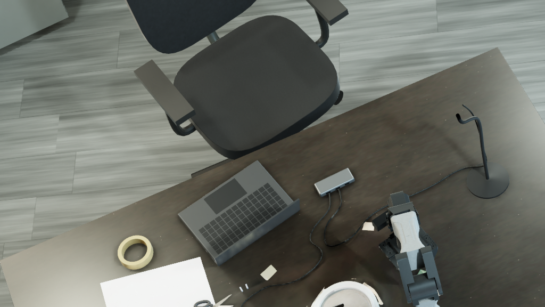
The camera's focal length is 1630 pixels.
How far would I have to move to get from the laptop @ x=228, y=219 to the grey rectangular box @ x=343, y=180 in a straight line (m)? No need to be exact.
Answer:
Approximately 0.3 m.
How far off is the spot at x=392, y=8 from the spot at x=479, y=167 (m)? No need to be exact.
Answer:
Roughly 1.5 m in a straight line.
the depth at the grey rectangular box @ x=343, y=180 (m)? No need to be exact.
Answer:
Approximately 4.7 m.
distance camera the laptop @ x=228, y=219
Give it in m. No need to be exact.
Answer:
Roughly 4.7 m from the viewpoint.
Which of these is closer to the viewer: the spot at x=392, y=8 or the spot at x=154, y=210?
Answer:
The spot at x=154, y=210 is closest.
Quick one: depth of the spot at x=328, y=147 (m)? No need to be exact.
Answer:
Close to 4.8 m.
